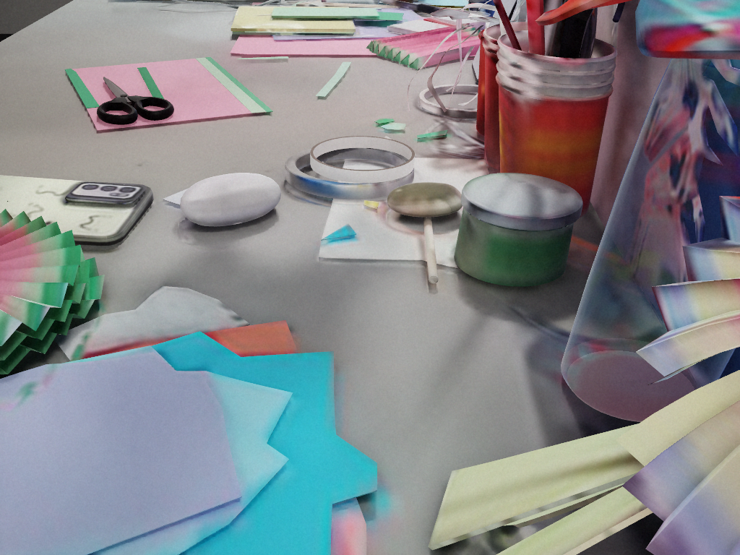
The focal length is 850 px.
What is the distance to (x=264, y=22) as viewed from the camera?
1026mm

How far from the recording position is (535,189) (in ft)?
1.55

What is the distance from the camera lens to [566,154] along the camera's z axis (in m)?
0.52

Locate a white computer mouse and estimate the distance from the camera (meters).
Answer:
[231,204], 0.510 meters

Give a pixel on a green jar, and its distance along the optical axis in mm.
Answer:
(549,255), 456 mm

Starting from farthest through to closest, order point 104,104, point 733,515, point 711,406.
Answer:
1. point 104,104
2. point 711,406
3. point 733,515

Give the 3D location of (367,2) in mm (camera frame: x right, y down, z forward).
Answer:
(-4, -388, 1193)

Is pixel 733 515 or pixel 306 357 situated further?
pixel 306 357

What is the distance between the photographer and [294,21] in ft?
3.40

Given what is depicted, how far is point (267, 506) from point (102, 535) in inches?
2.19

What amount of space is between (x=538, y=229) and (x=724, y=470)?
0.26 metres

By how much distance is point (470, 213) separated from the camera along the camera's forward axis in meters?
0.46

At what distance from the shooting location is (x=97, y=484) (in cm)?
29.9

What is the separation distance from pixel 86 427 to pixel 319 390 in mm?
94

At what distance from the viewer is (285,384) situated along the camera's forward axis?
14.33 inches

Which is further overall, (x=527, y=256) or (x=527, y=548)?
(x=527, y=256)

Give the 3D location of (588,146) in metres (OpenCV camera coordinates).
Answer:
(0.134, -0.080, 0.519)

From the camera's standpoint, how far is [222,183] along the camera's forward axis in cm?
52.4

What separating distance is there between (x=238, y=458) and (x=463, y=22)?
0.83m
